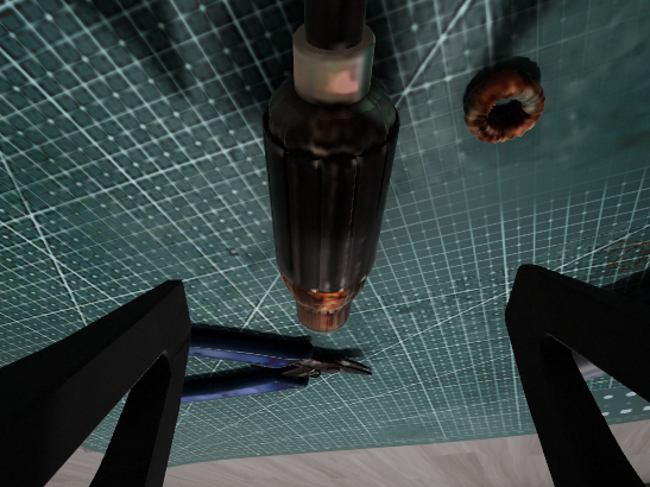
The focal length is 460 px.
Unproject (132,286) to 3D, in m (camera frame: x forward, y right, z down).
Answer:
(0.175, -0.074, 0.017)

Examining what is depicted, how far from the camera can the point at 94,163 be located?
12.6 cm

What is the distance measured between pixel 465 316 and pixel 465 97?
0.114 meters

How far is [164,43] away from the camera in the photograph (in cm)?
10.0

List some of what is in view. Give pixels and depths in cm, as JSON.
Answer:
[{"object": "motor armature", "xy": [332, 187], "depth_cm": 9.5}, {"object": "small copper wire coil", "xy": [521, 122], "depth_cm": 11.2}, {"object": "blue handled cutting pliers", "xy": [200, 343], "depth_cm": 19.7}]

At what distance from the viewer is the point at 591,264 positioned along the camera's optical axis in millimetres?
173

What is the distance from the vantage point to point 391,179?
13.5 centimetres

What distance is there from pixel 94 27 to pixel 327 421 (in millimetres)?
272

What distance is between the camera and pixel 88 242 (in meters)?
0.153

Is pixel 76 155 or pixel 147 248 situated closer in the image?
pixel 76 155

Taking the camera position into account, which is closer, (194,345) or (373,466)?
(194,345)

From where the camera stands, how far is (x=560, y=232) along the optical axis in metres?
0.157

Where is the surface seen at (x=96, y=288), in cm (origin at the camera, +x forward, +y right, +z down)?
(17.5, -8.8, 1.7)

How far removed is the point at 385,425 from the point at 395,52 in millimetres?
267

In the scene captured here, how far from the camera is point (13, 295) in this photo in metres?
0.177

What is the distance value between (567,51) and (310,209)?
2.66 inches

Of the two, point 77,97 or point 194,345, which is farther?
point 194,345

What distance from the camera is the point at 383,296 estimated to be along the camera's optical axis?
0.186 meters
